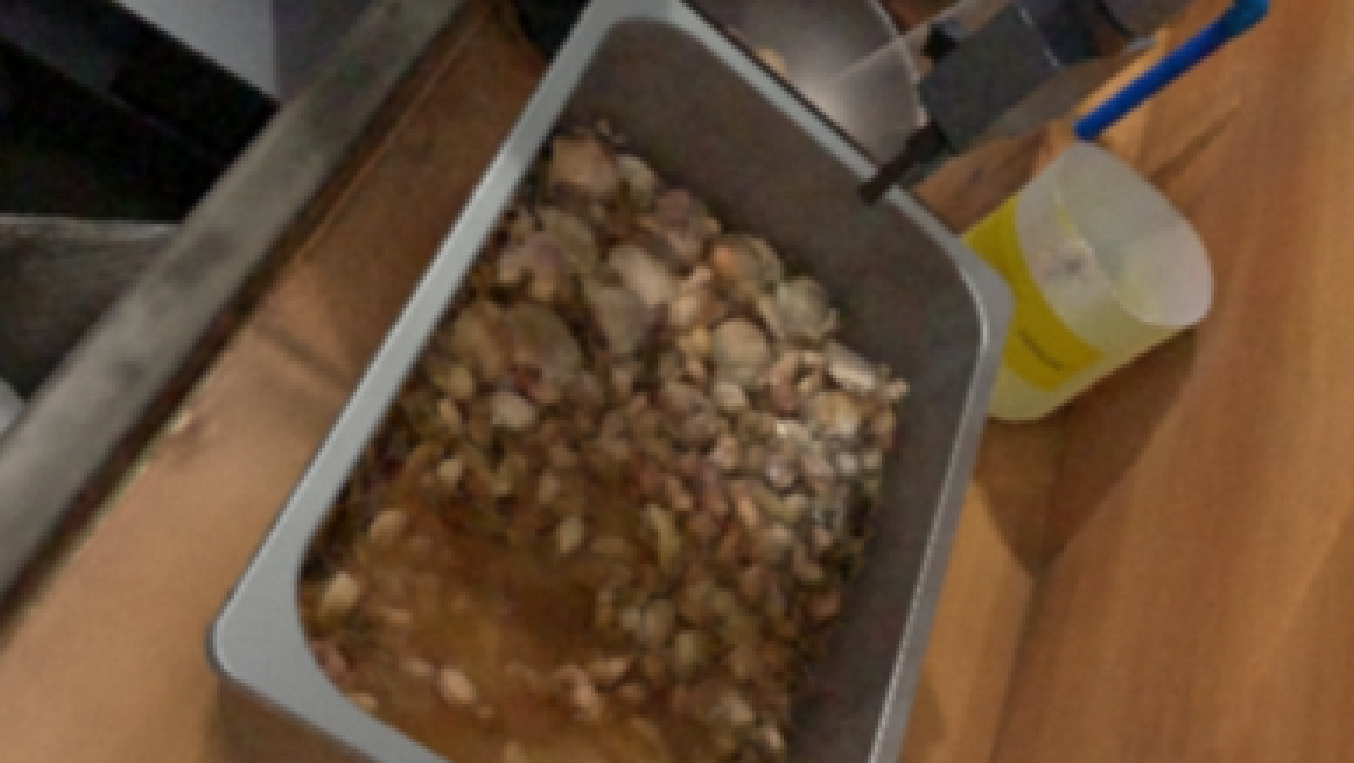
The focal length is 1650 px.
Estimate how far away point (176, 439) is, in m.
0.824
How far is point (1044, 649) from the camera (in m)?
1.147
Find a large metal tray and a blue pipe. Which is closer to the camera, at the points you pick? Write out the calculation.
Large metal tray: pixel (879, 250), depth ≈ 106.8 cm
Blue pipe: pixel (1138, 89), depth ≈ 145.6 cm
Depths: 106.8 < 145.6
Closer: large metal tray
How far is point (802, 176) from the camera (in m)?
1.037
